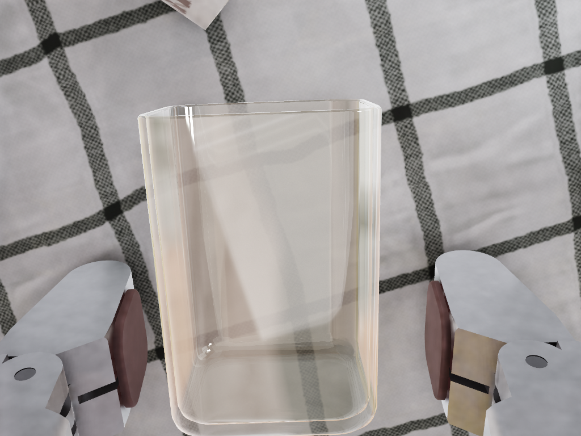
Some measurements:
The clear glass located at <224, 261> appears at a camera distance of 15.9 centimetres.
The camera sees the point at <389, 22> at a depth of 19.8 centimetres.
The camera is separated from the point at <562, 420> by 12.4 centimetres.
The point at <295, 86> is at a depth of 20.4 centimetres.
